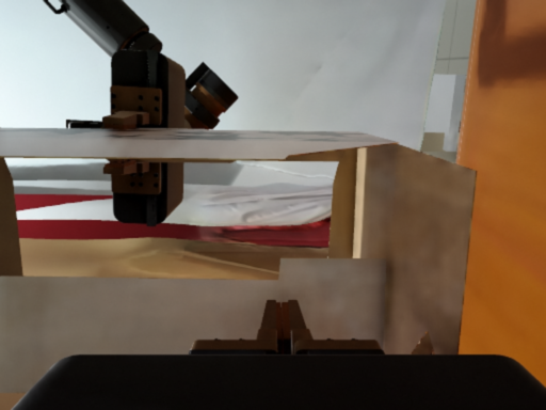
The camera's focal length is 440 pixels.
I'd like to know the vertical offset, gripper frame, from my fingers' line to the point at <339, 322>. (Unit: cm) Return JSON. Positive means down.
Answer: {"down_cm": 2.0}
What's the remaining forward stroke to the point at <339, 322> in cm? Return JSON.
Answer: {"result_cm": 3.1}
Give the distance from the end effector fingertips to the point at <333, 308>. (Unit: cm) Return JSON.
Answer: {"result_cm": 4.3}
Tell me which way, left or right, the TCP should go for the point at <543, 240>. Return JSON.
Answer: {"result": "right"}
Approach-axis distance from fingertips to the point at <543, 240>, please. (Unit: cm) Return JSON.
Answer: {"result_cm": 26.9}
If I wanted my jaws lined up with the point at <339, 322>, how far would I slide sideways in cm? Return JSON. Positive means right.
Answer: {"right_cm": 3.2}
